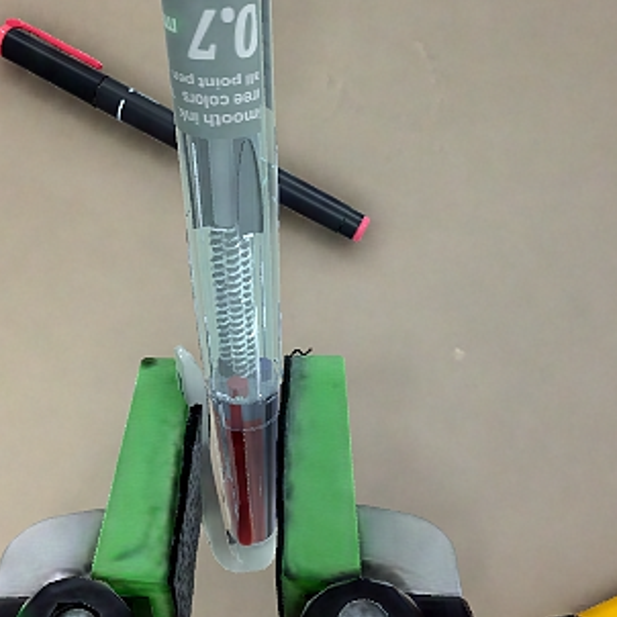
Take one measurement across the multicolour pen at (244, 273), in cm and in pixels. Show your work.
Real size ≈ 1.1 cm
Endpoints: (190, 275), (279, 272)
Size in pixels = √((279 − 190)² + (275 − 272)²) = 89 px
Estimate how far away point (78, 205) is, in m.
0.247
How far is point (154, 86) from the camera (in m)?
0.250
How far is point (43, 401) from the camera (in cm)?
24.2
